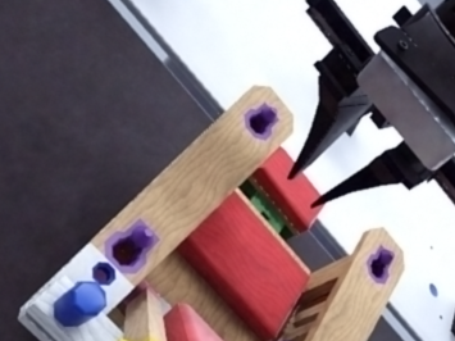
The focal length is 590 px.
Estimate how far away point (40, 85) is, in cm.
47.2
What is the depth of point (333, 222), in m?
0.660
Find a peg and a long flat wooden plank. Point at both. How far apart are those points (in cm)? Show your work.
Peg: at (72, 300), depth ~ 25.6 cm
Long flat wooden plank: at (167, 192), depth ~ 35.1 cm
Offset across the image ~ 5.6 cm
Depth offset = 35.1 - 25.6 = 9.5 cm
Straight-line distance = sqrt(offset across the image**2 + depth offset**2) = sqrt(5.6**2 + 9.5**2) = 11.0 cm
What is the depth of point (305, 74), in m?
0.746
